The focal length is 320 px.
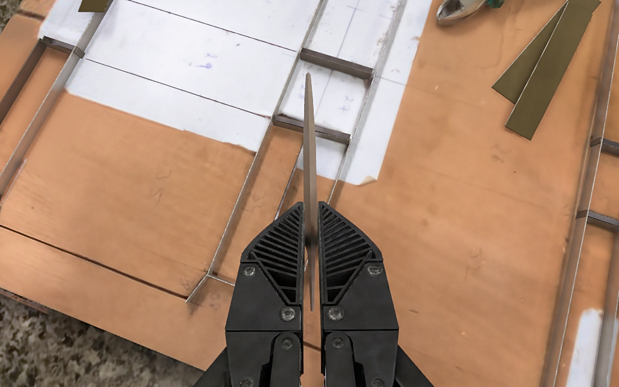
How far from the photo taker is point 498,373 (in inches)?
8.76

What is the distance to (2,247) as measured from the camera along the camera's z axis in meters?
0.246

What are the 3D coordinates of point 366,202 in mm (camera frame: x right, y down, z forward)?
(44, 7, 250)

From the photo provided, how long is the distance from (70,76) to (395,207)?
298 mm

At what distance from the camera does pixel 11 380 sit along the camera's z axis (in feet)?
0.789

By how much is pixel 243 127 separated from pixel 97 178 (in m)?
0.124

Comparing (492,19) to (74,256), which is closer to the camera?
(74,256)

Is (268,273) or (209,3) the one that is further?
(209,3)

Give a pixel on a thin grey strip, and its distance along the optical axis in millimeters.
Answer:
(308, 122), 181 millimeters

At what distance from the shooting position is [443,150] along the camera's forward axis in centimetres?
25.8

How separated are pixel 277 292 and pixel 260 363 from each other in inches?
1.10

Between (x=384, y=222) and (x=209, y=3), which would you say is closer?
(x=384, y=222)

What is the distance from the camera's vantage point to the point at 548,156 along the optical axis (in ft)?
0.838

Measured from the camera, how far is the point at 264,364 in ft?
0.302

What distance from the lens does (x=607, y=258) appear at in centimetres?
23.8

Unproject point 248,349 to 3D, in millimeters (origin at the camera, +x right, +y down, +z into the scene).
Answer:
(-18, 47, 96)

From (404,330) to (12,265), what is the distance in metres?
0.298

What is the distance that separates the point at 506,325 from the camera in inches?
9.02
